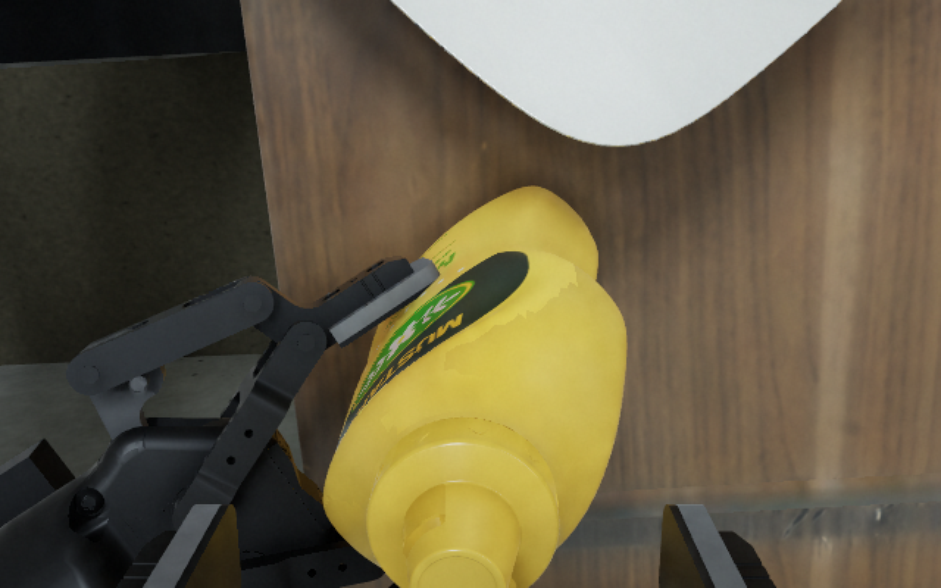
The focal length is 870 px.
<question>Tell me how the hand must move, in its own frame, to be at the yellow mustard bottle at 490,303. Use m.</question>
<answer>Right: 0.009 m / up: 0.034 m / forward: 0.049 m</answer>
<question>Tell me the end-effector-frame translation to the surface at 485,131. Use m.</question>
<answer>Right: 0.010 m / up: 0.064 m / forward: 0.179 m</answer>
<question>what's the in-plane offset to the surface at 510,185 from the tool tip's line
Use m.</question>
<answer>Right: 0.020 m / up: 0.043 m</answer>
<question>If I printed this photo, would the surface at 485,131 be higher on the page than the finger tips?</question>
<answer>Yes</answer>
